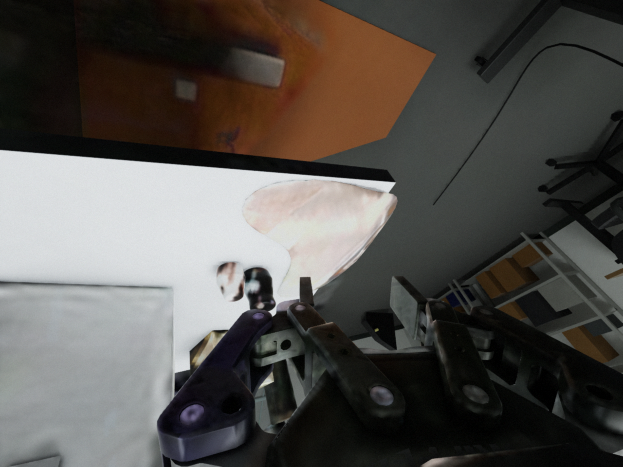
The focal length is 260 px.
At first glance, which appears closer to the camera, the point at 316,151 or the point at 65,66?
the point at 65,66

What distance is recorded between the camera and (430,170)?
1449 mm

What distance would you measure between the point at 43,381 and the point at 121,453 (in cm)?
11.6

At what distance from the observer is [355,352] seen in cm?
8.3

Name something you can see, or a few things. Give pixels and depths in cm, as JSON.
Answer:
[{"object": "pink cloth", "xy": [340, 224], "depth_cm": 41.4}]

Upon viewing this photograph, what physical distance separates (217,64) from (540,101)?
1513 mm

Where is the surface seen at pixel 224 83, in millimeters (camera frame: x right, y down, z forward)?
(-269, -461, 793)

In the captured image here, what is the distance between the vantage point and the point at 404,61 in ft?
2.960

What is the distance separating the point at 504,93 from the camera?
116.7cm

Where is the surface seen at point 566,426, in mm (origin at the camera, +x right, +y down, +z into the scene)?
(66, 50, 67)

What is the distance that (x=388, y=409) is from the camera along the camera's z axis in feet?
0.205

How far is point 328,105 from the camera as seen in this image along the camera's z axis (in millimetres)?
949

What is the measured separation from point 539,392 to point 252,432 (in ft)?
0.351

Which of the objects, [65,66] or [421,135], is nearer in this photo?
[65,66]

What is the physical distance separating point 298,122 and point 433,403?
101.2 cm

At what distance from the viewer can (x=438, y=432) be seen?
64 millimetres

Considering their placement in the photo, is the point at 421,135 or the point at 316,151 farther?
the point at 421,135

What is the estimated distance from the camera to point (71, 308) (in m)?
0.331
